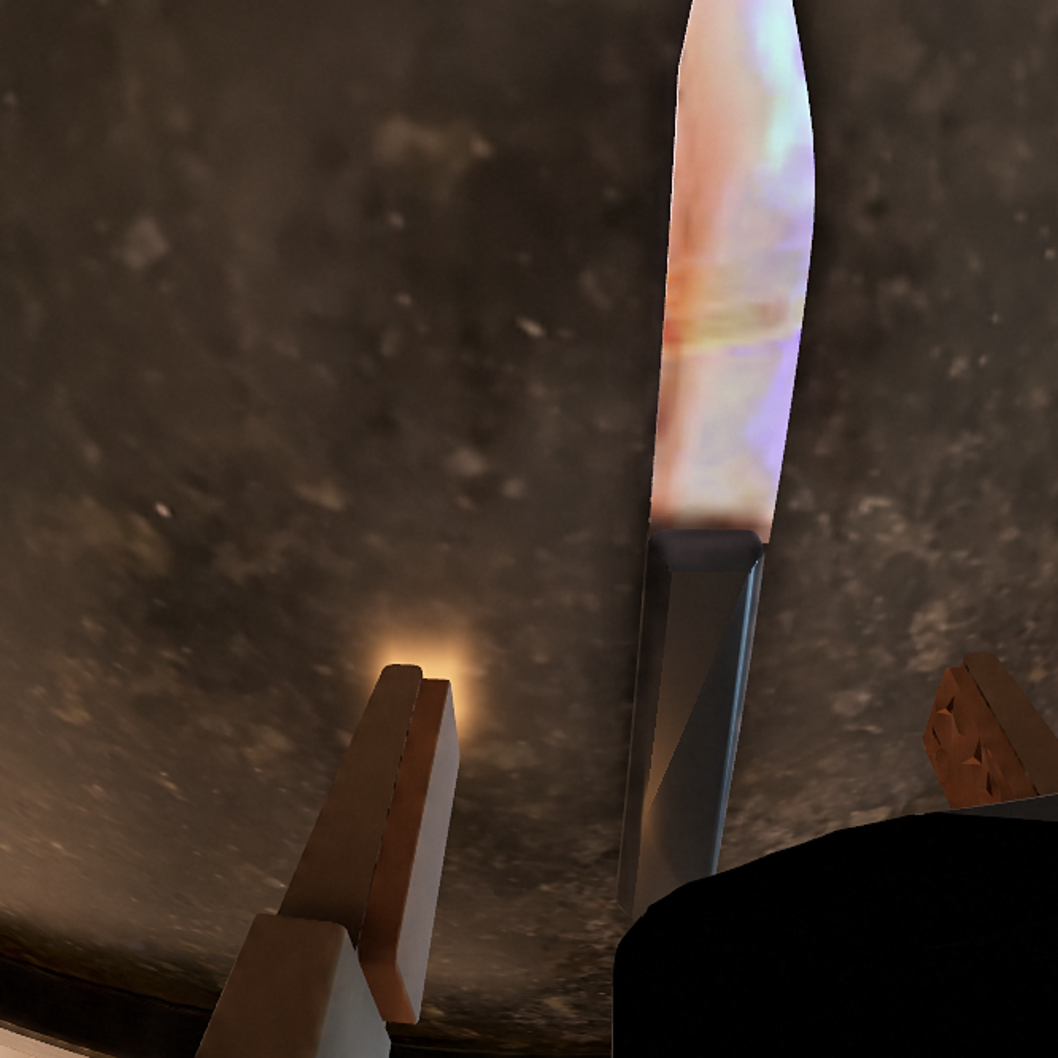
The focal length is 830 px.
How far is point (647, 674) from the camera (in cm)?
10.6
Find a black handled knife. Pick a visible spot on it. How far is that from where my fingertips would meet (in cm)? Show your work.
Where the fingertips would meet: at (699, 719), depth ≈ 8.7 cm
Black handled knife: at (764, 229), depth ≈ 8.0 cm
Ahead = object depth − fingertip depth = 8.0 − 8.7 = -0.7 cm
Right of the fingertips ≈ 0.6 cm
Down from the fingertips ≈ -5.2 cm
Distance = √(ahead² + right² + down²) = √((-0.7)² + 0.6² + (-5.2)²) = 5.3 cm
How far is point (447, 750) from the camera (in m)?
0.080
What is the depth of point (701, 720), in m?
0.108
